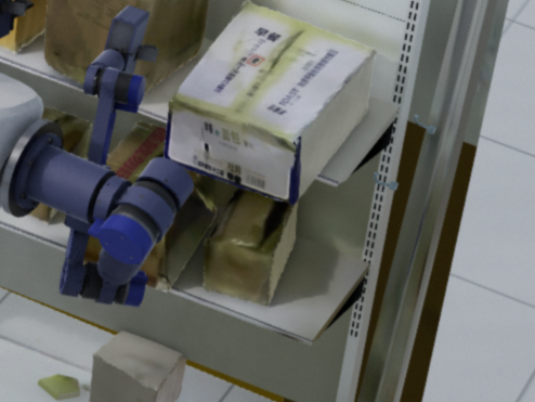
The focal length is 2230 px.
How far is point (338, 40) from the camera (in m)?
4.322
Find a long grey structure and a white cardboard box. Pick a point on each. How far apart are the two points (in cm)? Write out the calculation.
Long grey structure: pixel (426, 154), depth ≈ 441.2 cm
White cardboard box: pixel (224, 124), depth ≈ 407.7 cm
Offset across the image ≈ 38.3 cm
Depth offset = 441.2 - 407.7 = 33.5 cm
Straight-line distance = √(offset across the image² + depth offset²) = √(38.3² + 33.5²) = 50.9 cm
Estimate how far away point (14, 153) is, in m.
3.556
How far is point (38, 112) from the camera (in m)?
3.636
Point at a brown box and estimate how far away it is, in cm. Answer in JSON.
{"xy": [266, 237], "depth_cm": 450.6}
